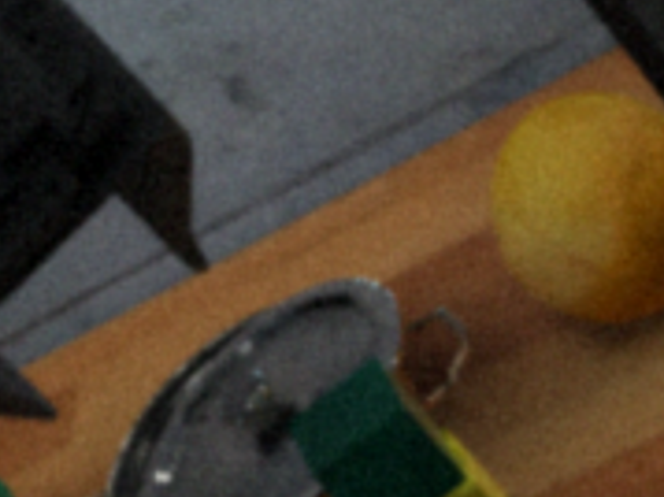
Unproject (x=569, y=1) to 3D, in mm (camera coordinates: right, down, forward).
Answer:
(72, -74, 1098)

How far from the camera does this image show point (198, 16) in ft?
3.616

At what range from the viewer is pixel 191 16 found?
110.2 centimetres

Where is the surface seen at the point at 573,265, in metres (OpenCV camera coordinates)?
(0.065, 0.005, 0.988)

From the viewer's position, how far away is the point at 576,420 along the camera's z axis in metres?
1.003

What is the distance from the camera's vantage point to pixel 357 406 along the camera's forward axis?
917mm

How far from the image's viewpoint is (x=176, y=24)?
1104 mm

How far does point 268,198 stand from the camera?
1.147 metres

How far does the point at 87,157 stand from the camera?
2.669 feet

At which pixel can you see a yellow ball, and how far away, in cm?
(639,194), 98.3 cm

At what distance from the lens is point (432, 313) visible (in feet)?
3.390
